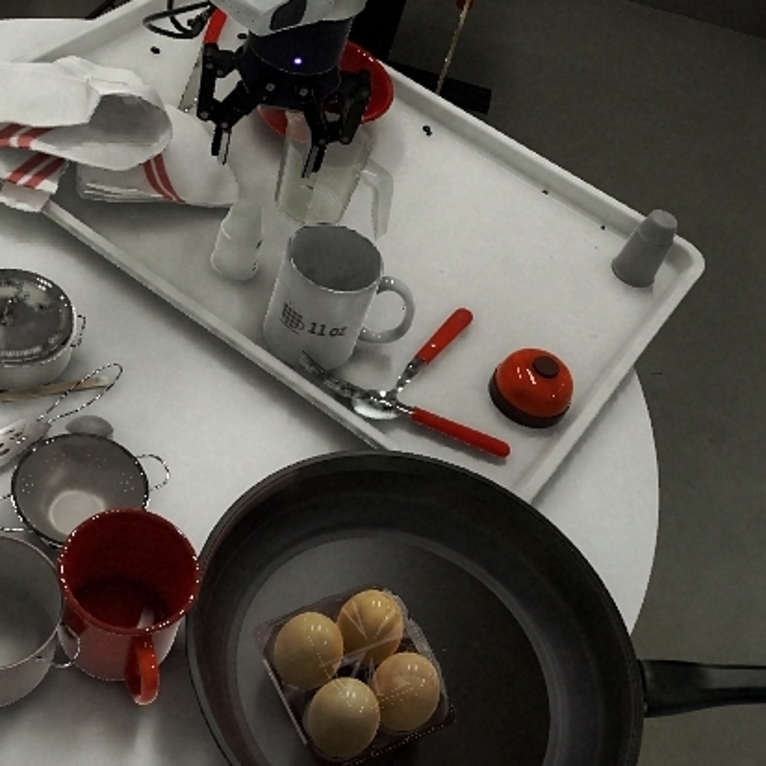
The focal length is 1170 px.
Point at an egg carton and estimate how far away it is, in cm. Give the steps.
Position in the image: (336, 668)
Edges: (324, 597), (389, 750)
Span in the image = √((389 - 324)² + (750 - 597)²) = 166 px
Real span ≈ 10.3 cm
Depth = focal length × real span / span in the image = 1170 × 10.3 / 166 = 72.6 cm
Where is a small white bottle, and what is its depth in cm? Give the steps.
Position in the image: (243, 247)
Edges: (228, 280), (253, 200)
Span in the image = √((253 - 228)² + (280 - 200)²) = 84 px
Real span ≈ 7.7 cm
Depth = focal length × real span / span in the image = 1170 × 7.7 / 84 = 107.2 cm
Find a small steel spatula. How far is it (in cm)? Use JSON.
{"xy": [23, 433], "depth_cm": 88.9}
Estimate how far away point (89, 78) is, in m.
1.116
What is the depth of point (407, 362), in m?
1.023
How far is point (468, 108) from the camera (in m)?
2.517
